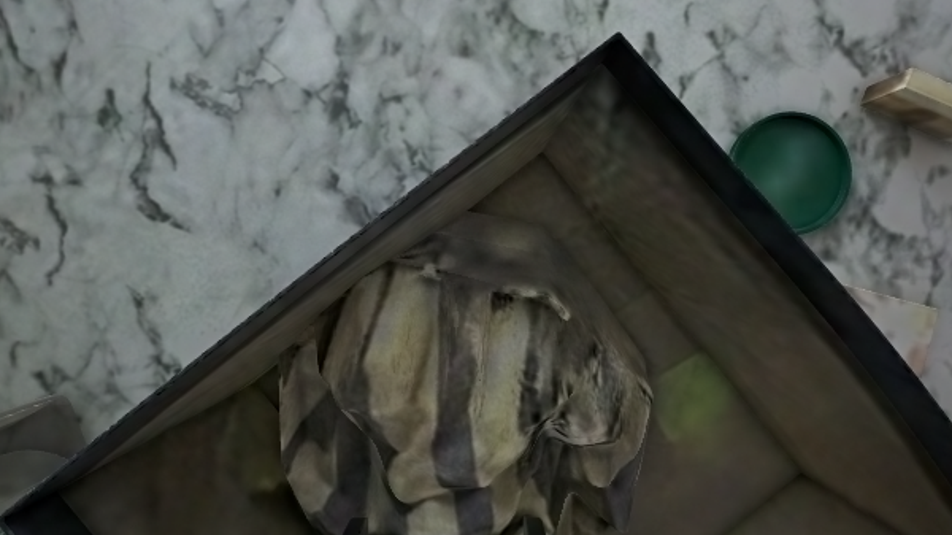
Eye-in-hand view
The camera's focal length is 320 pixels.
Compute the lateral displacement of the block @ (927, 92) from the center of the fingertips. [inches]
12.1 in right
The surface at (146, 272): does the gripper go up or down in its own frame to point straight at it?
Up
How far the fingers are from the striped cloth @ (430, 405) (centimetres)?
4.7 cm
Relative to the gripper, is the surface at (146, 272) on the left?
Yes
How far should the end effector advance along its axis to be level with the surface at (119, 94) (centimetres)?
9.9 cm
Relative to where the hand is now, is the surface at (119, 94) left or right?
Left
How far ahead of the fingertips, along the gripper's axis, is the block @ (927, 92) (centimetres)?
8.3 cm
